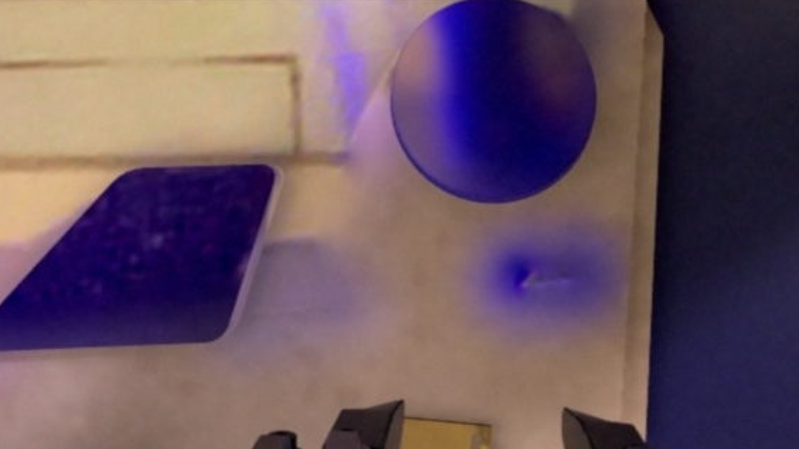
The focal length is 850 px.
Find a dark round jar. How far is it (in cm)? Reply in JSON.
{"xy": [462, 103], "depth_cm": 24.3}
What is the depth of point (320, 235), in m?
0.284
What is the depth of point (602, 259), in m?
0.281
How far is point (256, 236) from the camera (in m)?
0.271
